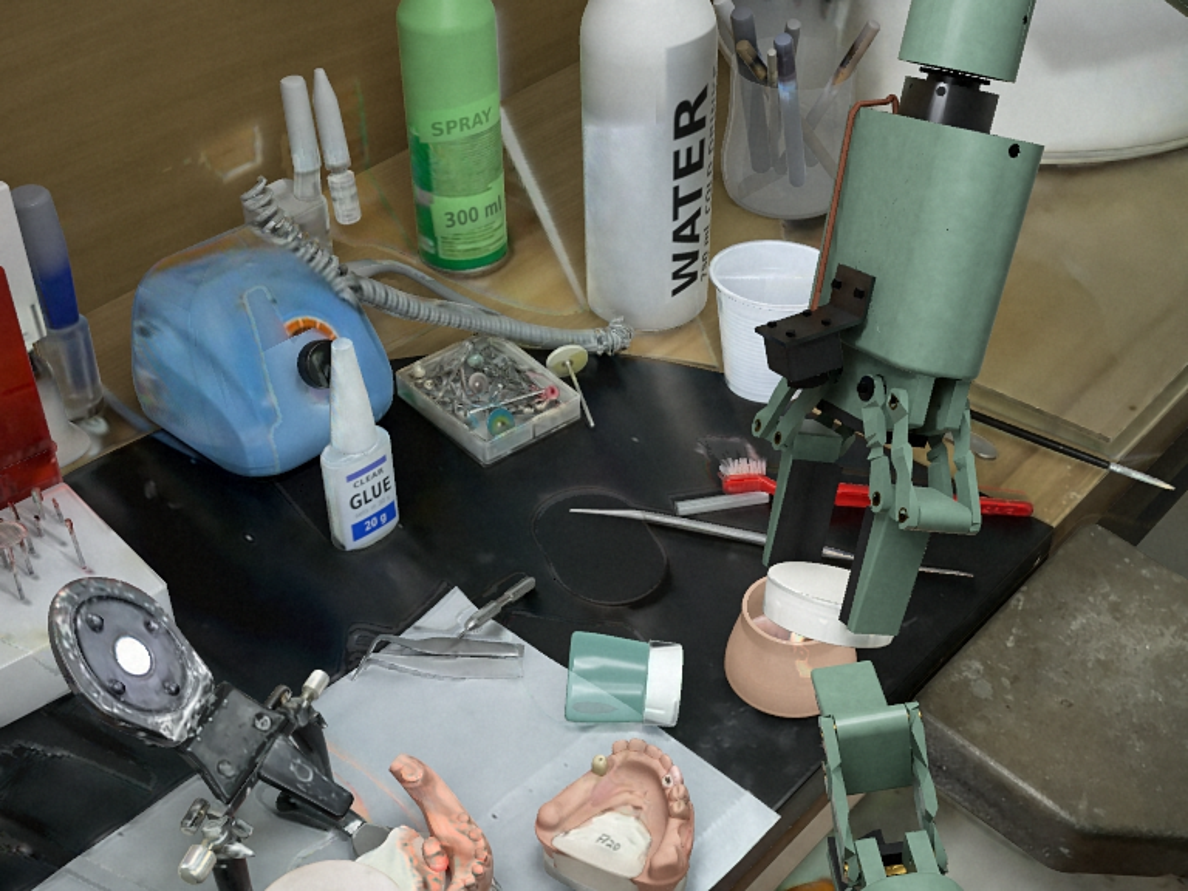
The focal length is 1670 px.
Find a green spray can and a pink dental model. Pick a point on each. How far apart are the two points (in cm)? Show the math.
Green spray can: at (469, 212), depth: about 107.0 cm
Pink dental model: at (596, 815), depth: about 70.6 cm
Difference in the image plane: about 31.6 cm
Depth difference = 107.0 - 70.6 = 36.4 cm
Straight-line distance = sqrt(difference in the image plane^2 + depth difference^2) = sqrt(31.6^2 + 36.4^2) = 48.2 cm
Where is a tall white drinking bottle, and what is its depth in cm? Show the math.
Location: (669, 195)
Edge pixels: (583, 165), (713, 165)
Span in the image = 713 - 583 = 130 px
Physical span: about 7.7 cm
Distance = focal length * physical span / span in the image = 1670 * 7.7 / 130 = 98.9 cm
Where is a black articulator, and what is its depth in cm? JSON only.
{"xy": [109, 619], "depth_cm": 65.8}
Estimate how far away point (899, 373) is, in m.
0.653
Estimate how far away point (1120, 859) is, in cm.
78.5
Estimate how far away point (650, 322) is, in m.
1.037
